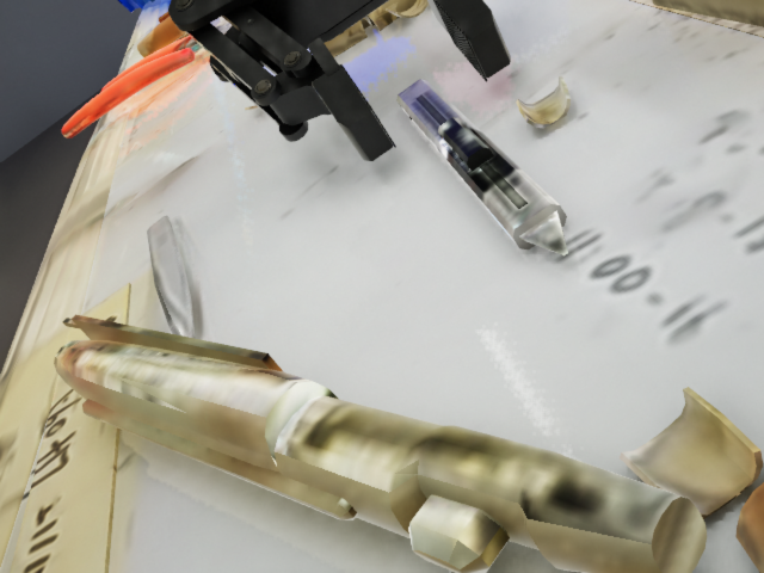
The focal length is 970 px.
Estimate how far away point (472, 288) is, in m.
0.173
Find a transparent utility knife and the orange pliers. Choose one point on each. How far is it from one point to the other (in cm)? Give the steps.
Transparent utility knife: at (455, 134), depth ≈ 21.2 cm
Orange pliers: at (135, 78), depth ≈ 55.4 cm
Gap across the image ≈ 17.9 cm
Depth gap = 55.4 − 21.2 = 34.2 cm
Straight-line distance = √(gap across the image² + depth gap²) = √(17.9² + 34.2²) = 38.6 cm
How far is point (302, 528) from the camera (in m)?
0.147
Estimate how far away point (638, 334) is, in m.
0.136
